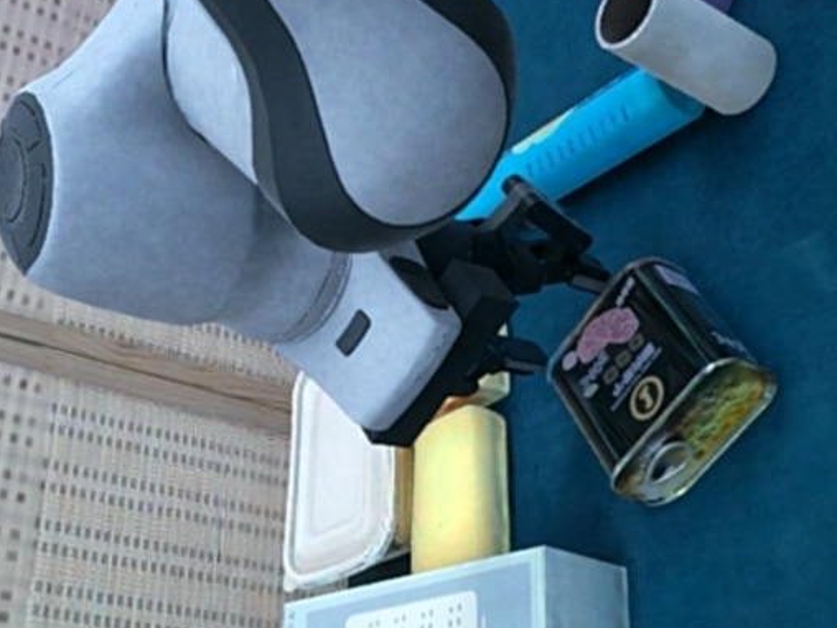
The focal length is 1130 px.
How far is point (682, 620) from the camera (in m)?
0.588
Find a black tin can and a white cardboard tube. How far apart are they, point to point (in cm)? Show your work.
Black tin can: pixel (663, 348), depth ≈ 58.4 cm
White cardboard tube: pixel (701, 37), depth ≈ 60.8 cm
Offset across the image ≈ 16.9 cm
Depth offset = 60.8 - 58.4 = 2.4 cm
Total distance = sqrt(offset across the image^2 + depth offset^2) = sqrt(16.9^2 + 2.4^2) = 17.1 cm
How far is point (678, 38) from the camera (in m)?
0.603
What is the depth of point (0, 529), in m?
1.125
